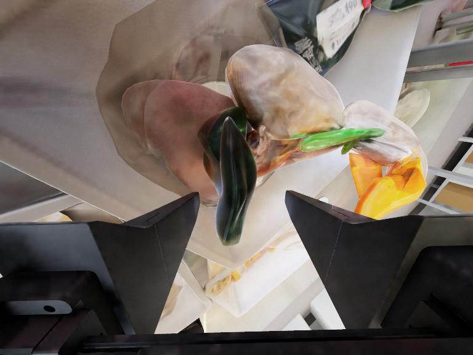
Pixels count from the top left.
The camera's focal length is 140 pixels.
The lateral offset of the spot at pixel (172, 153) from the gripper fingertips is 11.0cm left.
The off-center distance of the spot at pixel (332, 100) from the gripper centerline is 12.0cm right.
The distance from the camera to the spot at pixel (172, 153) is 24.3cm.
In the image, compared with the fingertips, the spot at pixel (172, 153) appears higher.
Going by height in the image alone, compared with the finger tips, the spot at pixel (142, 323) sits lower.
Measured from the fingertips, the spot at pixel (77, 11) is 16.4cm away.
